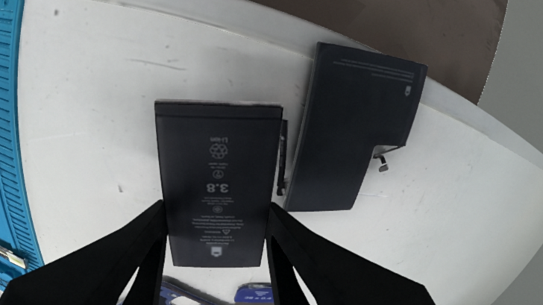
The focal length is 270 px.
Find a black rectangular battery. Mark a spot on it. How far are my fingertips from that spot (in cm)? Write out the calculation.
Where the fingertips would meet: pixel (216, 212), depth ≈ 10.9 cm
Black rectangular battery: pixel (215, 165), depth ≈ 9.4 cm
Ahead = object depth − fingertip depth = 9.4 − 10.9 = -1.5 cm
Right of the fingertips ≈ 0.1 cm
Down from the fingertips ≈ -2.4 cm
Straight-line distance = √(ahead² + right² + down²) = √((-1.5)² + 0.1² + (-2.4)²) = 2.8 cm
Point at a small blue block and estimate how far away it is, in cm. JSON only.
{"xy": [255, 294], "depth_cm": 17.0}
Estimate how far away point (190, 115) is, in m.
0.087
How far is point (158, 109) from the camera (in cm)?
8.6
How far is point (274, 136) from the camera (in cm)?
9.1
